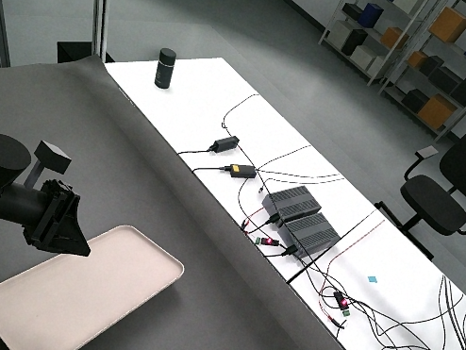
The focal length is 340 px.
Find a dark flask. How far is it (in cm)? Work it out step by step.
Pixel: (164, 71)
Opposite edges: (161, 88), (169, 49)
Span in the image = √((169 - 161)² + (88 - 49)²) = 40 px
Actual span ≈ 16.9 cm
Depth = focal length · actual span / span in the image = 340 · 16.9 / 40 = 143.6 cm
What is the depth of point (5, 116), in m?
1.066
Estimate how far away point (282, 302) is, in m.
1.049
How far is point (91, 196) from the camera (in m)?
1.012
